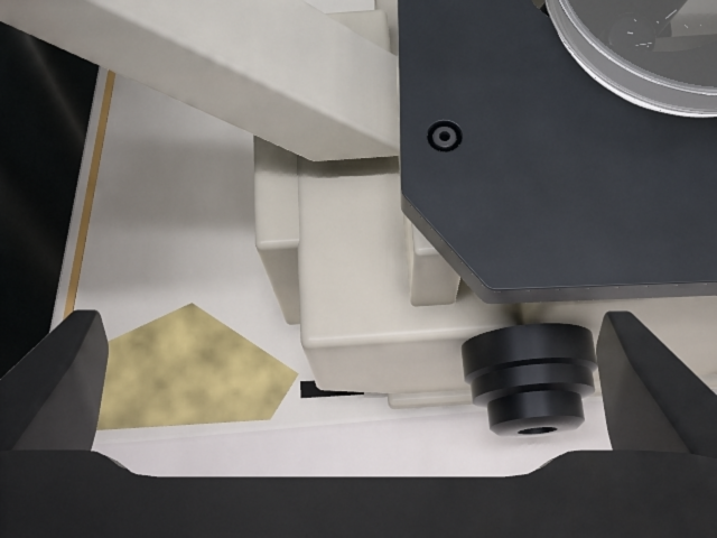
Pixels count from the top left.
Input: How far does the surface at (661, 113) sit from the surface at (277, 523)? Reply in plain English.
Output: About 24.6 cm apart.
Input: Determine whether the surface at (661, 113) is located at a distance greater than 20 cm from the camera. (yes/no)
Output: yes
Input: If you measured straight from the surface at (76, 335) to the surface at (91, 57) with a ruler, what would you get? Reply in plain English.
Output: Somewhere around 12.4 cm.
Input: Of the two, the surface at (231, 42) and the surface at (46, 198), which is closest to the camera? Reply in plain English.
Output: The surface at (231, 42), it seems.
